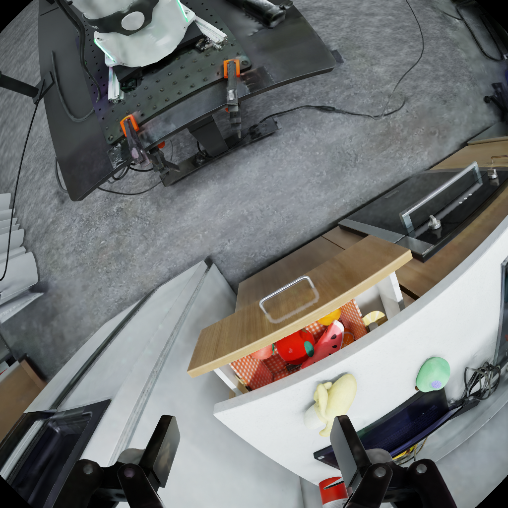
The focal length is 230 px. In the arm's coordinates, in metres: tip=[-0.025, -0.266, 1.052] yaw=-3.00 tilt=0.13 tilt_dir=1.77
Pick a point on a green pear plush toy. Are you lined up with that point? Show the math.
Green pear plush toy: at (440, 369)
Spot straight below the gripper: (252, 222)
Error right in the image ≈ 0.358 m
Error up in the image ≈ -0.168 m
Image right, in the arm's axes = (cos(yaw), sin(yaw)) = (cos(-3.00), sin(-3.00)) = (-0.990, -0.141)
Image up, in the arm's axes = (-sin(yaw), cos(yaw)) = (0.141, -0.990)
Move = error right · image right + error up · image up = 0.358 · (-0.990, -0.141) + (-0.168) · (0.141, -0.990) = (-0.378, 0.116) m
Goal = tip + move = (-0.025, -0.266) + (-0.378, 0.116) = (-0.403, -0.150) m
Length of the move = √((-0.378)² + 0.116²) = 0.395 m
Lined up (within 0.02 m)? 0.395 ≥ 0.02, so no
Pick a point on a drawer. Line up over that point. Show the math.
Drawer: at (331, 289)
Spot straight below the gripper: (252, 222)
Error right in the image ≈ 0.133 m
Error up in the image ≈ -0.030 m
Image right, in the arm's axes = (cos(yaw), sin(yaw)) = (cos(-3.00), sin(-3.00)) = (-0.990, -0.141)
Image up, in the arm's axes = (-sin(yaw), cos(yaw)) = (0.141, -0.990)
Move = error right · image right + error up · image up = 0.133 · (-0.990, -0.141) + (-0.030) · (0.141, -0.990) = (-0.136, 0.011) m
Goal = tip + move = (-0.025, -0.266) + (-0.136, 0.011) = (-0.161, -0.255) m
Length of the move = √((-0.136)² + 0.011²) = 0.136 m
Lined up before the move (within 0.02 m)? 0.136 ≥ 0.02, so no
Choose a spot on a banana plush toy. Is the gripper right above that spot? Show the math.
Banana plush toy: at (329, 397)
Spot straight below the gripper: (252, 222)
Error right in the image ≈ 0.124 m
Error up in the image ≈ -0.184 m
Image right, in the arm's axes = (cos(yaw), sin(yaw)) = (cos(-3.00), sin(-3.00)) = (-0.990, -0.141)
Image up, in the arm's axes = (-sin(yaw), cos(yaw)) = (0.141, -0.990)
Move = error right · image right + error up · image up = 0.124 · (-0.990, -0.141) + (-0.184) · (0.141, -0.990) = (-0.149, 0.165) m
Goal = tip + move = (-0.025, -0.266) + (-0.149, 0.165) = (-0.174, -0.101) m
Length of the move = √((-0.149)² + 0.165²) = 0.222 m
Lined up (within 0.02 m)? 0.222 ≥ 0.02, so no
